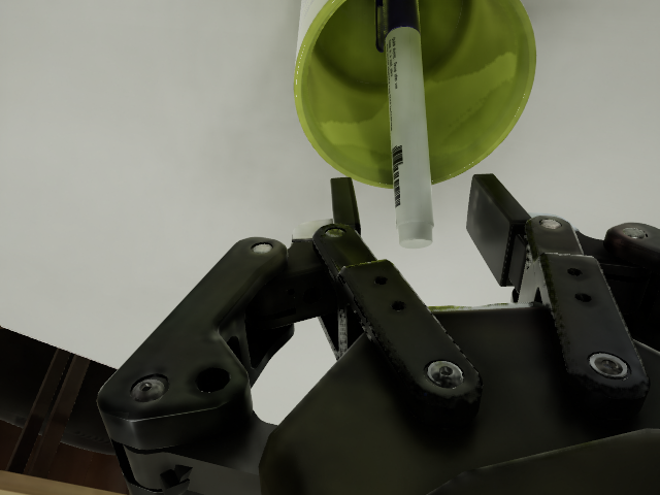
1. How much space is there between your fingertips and the white marker at pixel (403, 43) (m)? Number only.
0.076
2. Could you tell me how far to the left or right the point at (27, 203) is from the fingers (m)?
left: 0.220
3. How much reach is still needed along the approach axis to get level with the point at (27, 203) (m)? Number only.
0.144
4. Sideways, where's the point at (23, 5) compared to the fingertips (m)?
left: 0.174
5. How far is the point at (384, 140) laterally from where the fingertips are (m)?
left: 0.001
6. Which vertical way does the arm shift, in its camera's picture, to aim straight at the point at (27, 203)?
down
7. Along the tool's pointing axis, how far past the tip is the point at (23, 5) (m)? Number only.
0.119
8. In gripper-forward terms, how far away is the point at (384, 140) from the tips (m)? Number only.
0.062
